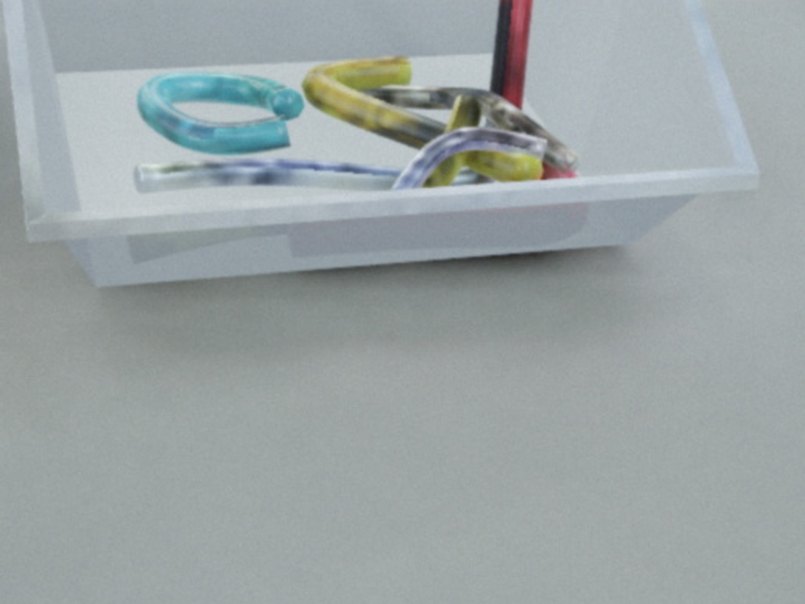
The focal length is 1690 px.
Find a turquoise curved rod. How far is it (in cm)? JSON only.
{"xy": [239, 133], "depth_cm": 27.0}
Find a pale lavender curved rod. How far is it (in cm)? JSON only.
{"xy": [471, 140], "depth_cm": 26.1}
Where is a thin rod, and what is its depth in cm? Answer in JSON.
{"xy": [347, 176], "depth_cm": 26.3}
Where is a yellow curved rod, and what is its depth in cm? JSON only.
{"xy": [397, 124], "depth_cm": 27.3}
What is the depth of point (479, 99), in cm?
27.7
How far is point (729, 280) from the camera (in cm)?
25.6
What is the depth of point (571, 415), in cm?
22.2
